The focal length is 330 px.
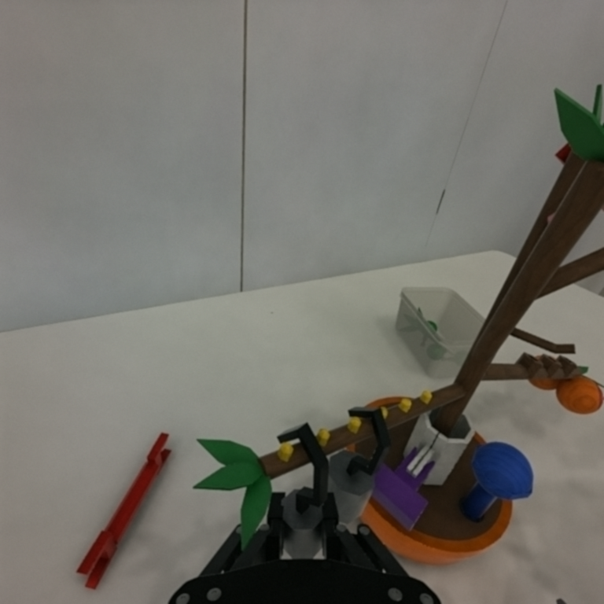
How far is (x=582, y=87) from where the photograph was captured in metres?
0.671

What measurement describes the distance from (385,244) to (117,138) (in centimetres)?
46.0

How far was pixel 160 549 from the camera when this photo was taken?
231 millimetres

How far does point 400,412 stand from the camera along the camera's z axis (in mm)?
180

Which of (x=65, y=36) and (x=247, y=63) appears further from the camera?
(x=247, y=63)

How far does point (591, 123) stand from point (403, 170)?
49.7 cm

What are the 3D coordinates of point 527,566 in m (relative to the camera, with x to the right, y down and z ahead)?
(0.169, 0.198, 0.248)

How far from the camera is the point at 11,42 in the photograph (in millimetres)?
280

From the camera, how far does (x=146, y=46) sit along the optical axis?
323mm

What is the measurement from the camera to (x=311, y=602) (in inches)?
4.21

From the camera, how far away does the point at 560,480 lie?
0.311 metres

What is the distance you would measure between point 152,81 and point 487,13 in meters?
0.485

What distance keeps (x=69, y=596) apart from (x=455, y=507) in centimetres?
26.1

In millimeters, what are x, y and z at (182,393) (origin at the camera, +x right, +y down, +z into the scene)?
(-125, 96, 346)

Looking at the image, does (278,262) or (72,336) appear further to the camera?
(278,262)

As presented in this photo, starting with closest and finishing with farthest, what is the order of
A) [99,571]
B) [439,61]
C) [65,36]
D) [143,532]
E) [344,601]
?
[344,601]
[99,571]
[143,532]
[65,36]
[439,61]

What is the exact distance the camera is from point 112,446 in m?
0.289
